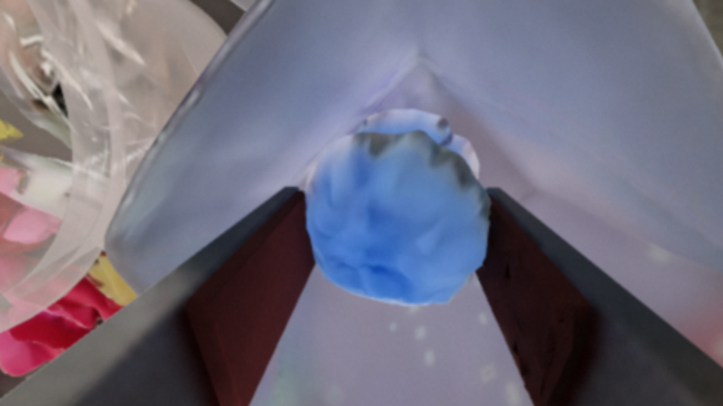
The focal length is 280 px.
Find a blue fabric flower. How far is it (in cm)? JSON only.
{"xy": [362, 221], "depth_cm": 6.5}
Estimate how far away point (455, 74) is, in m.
0.09
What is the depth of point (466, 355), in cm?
8.2
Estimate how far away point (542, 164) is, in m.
0.09
